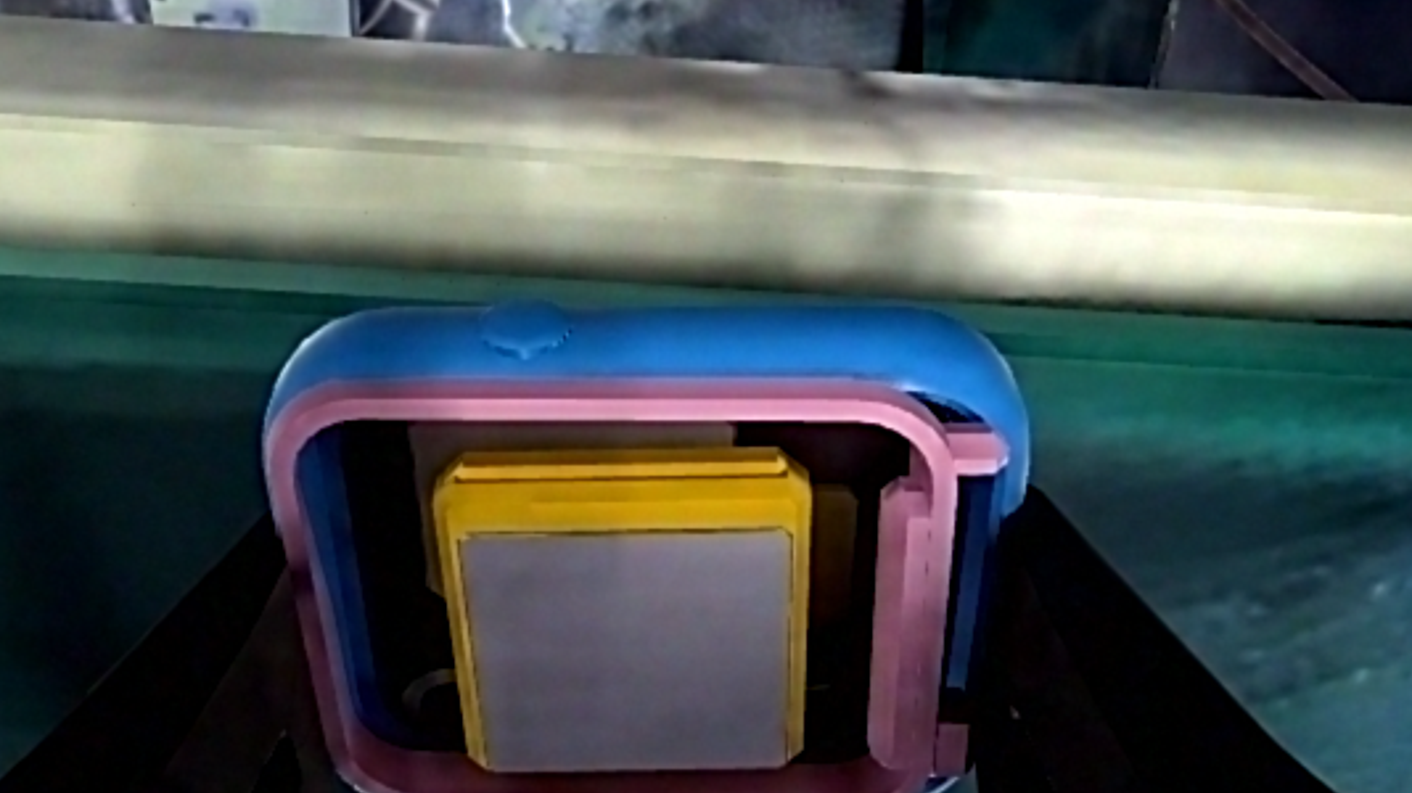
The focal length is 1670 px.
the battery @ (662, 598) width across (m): 0.02
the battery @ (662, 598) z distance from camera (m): 0.10
